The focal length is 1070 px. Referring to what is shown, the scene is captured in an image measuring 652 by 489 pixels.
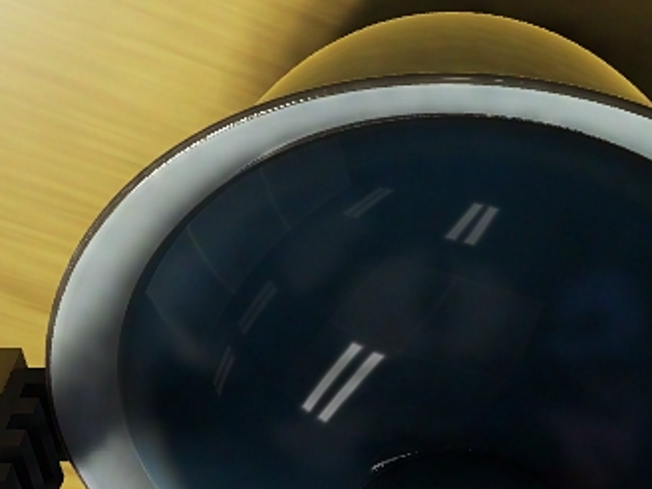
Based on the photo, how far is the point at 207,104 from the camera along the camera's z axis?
0.147 meters

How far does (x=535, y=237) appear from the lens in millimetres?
91

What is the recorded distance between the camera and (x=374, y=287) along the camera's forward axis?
0.093 m

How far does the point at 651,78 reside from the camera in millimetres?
138

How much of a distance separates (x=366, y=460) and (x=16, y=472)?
3.4 cm

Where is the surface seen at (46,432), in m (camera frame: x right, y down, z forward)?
(-0.028, 0.019, 0.113)

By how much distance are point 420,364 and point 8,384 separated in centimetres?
4.4

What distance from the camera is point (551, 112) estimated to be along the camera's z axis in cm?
8.8

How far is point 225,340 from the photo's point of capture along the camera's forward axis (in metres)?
0.100

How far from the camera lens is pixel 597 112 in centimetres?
8.6

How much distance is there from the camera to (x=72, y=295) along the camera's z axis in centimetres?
10.4

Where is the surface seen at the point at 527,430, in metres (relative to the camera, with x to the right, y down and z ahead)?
(0.018, 0.017, 0.095)

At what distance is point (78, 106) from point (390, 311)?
73 millimetres

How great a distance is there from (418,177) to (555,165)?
0.040 ft

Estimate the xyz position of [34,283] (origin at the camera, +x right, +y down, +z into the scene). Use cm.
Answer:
(-4.4, 0.6, 17.1)

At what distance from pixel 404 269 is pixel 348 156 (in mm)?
11

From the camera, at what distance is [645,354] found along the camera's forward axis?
0.094 meters
